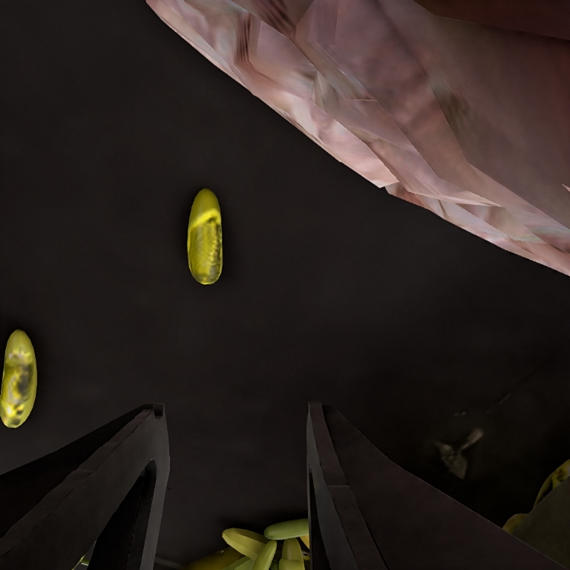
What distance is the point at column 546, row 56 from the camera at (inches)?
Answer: 1.2
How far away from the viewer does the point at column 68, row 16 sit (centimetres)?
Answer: 14.9
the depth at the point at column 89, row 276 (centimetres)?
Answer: 18.6
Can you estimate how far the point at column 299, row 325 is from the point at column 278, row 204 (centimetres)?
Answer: 4.8
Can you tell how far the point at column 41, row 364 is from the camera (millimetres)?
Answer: 202
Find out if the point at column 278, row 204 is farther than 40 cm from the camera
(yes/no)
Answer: no
